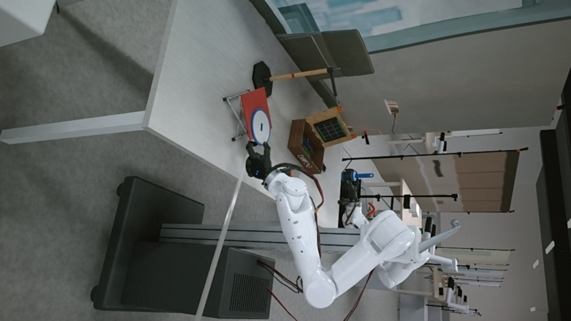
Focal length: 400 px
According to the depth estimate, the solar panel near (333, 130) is one hundred ninety-seven centimetres from the camera.
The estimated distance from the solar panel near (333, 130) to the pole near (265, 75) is forty-nine centimetres.
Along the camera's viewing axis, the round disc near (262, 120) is one hundred forty-seven centimetres out.
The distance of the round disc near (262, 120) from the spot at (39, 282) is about one hundred five centimetres.
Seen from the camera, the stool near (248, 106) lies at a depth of one hundred forty centimetres.
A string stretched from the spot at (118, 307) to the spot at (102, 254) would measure twenty-five centimetres.
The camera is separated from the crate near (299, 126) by one hundred eighty-seven centimetres.
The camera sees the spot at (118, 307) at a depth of one hundred sixty-eight centimetres.
